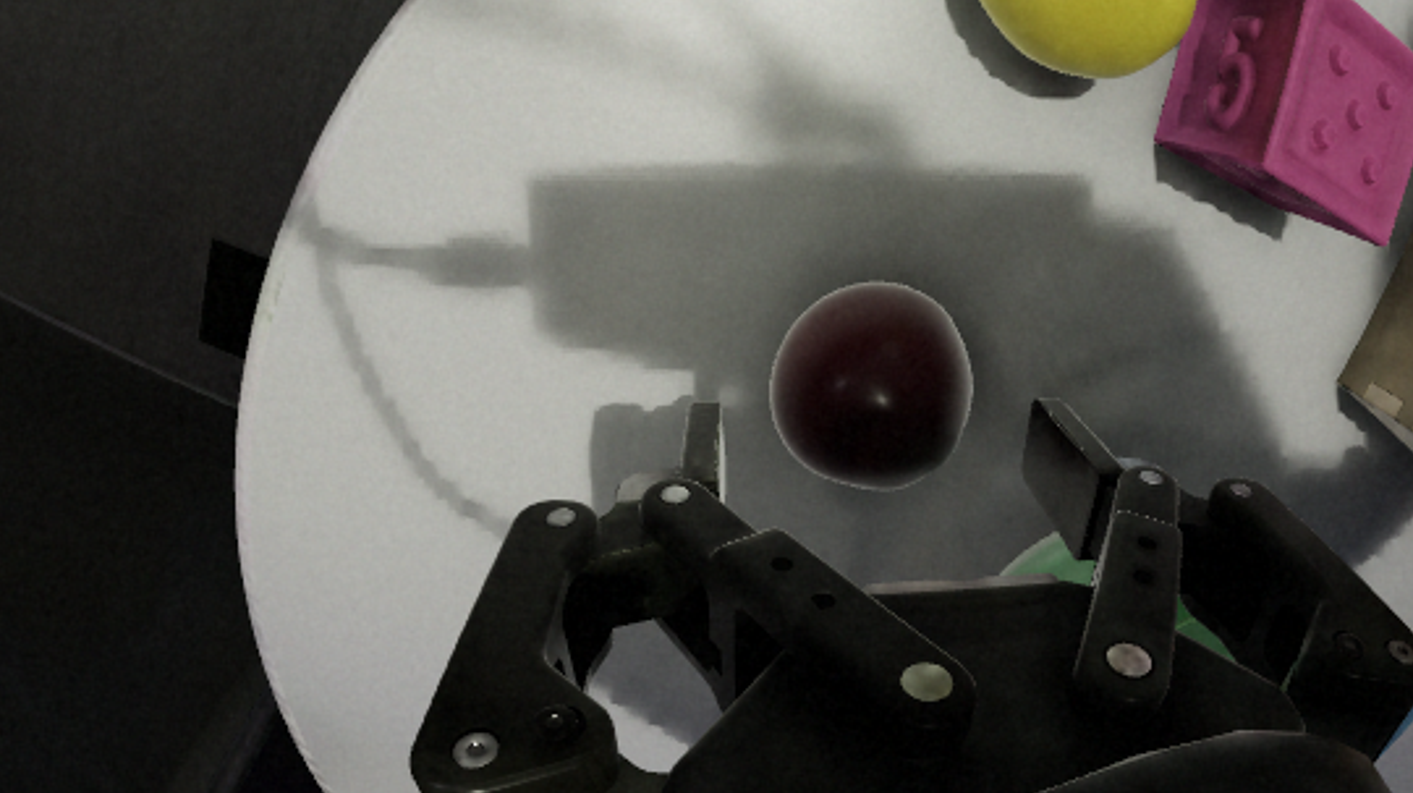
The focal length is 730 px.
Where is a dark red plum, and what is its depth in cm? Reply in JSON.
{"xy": [885, 380], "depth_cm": 15.5}
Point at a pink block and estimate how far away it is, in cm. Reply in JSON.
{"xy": [1288, 98], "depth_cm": 12.0}
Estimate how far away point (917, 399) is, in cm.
15.6
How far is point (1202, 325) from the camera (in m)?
0.201
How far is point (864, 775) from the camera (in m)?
0.072
